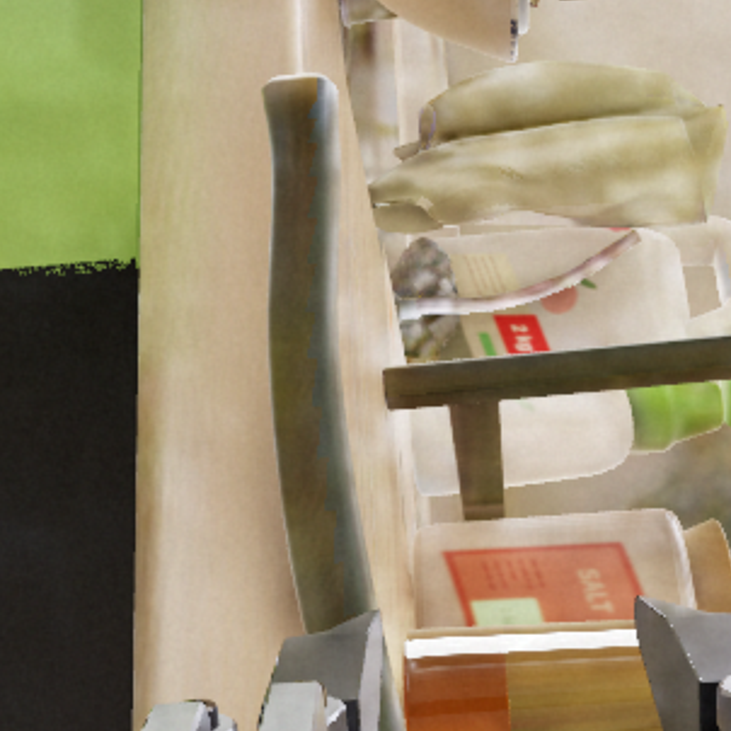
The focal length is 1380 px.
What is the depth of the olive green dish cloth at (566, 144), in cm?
83.8
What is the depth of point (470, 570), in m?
0.650
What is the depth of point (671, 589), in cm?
63.8
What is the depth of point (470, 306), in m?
0.823
